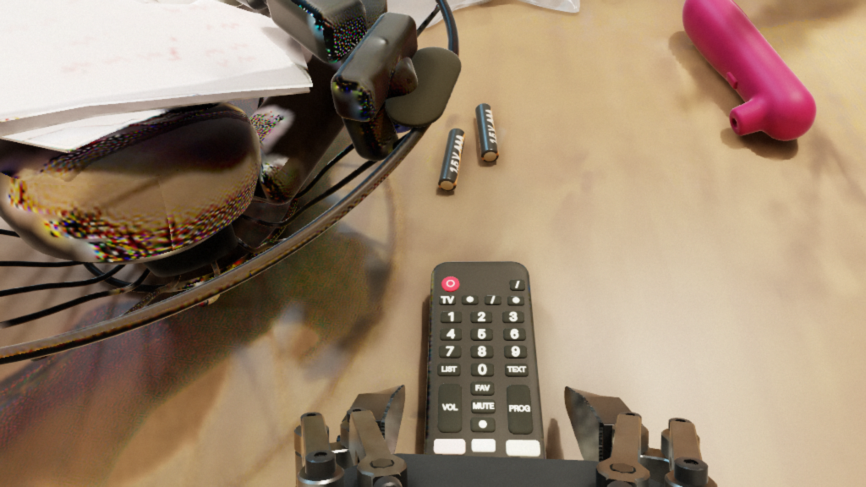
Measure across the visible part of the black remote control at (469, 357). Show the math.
Physical span: about 4.5 cm
Edges: (428, 356), (536, 360)
Span in pixels = sqrt((536 - 428)^2 + (360 - 356)^2) = 108 px
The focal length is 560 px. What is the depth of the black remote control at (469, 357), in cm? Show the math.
Distance from the camera = focal length * physical span / span in pixels = 560 * 4.5 / 108 = 23.3 cm
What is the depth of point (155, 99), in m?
0.178
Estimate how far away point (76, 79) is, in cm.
17.0
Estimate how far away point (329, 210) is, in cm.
18.0
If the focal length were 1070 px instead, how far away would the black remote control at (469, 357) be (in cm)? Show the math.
Distance from the camera = focal length * physical span / span in pixels = 1070 * 4.5 / 108 = 44.6 cm
